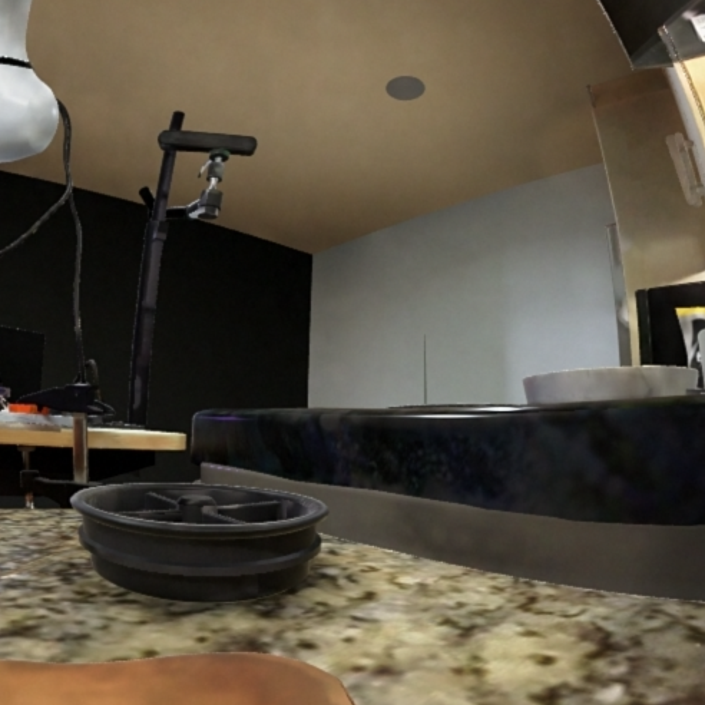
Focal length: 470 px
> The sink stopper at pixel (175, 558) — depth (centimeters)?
Estimated at 10.8 centimetres.
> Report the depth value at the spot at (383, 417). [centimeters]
Roughly 19.7 centimetres.
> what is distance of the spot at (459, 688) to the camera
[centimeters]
7.2 centimetres, roughly.
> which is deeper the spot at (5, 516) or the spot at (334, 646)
The spot at (5, 516), by depth.
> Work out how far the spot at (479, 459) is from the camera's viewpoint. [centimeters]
Maybe 16.1 centimetres.
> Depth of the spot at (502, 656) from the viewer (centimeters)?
Looks like 8.3 centimetres.
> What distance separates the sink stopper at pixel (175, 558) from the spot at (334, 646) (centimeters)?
~4.8 centimetres
